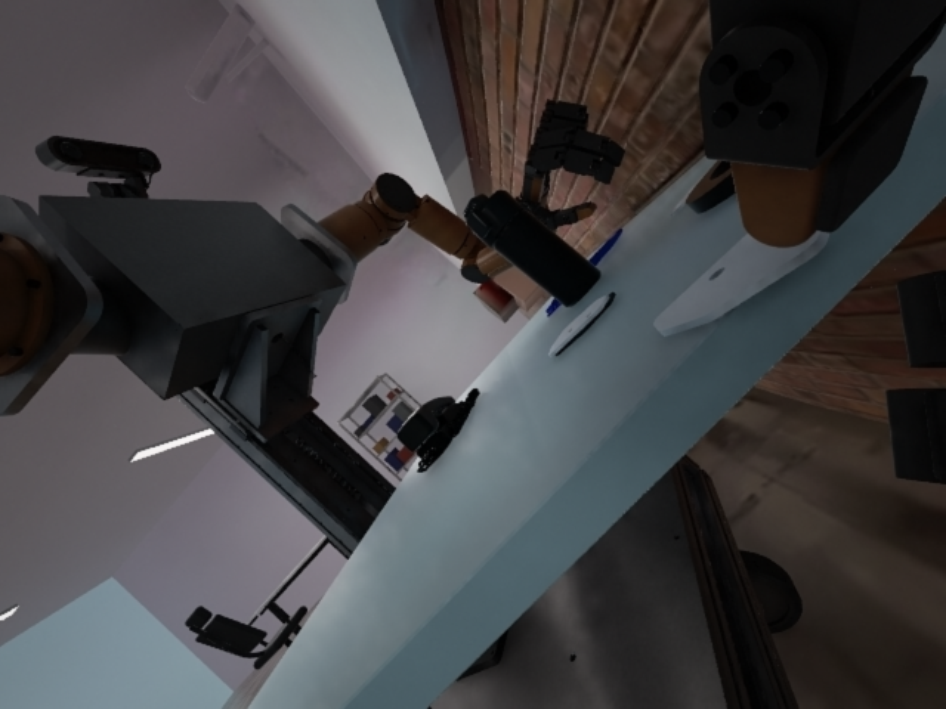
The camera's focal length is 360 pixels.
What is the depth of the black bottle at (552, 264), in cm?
50.2
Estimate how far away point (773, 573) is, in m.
0.65
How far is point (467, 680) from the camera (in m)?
0.67
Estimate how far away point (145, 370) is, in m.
0.53
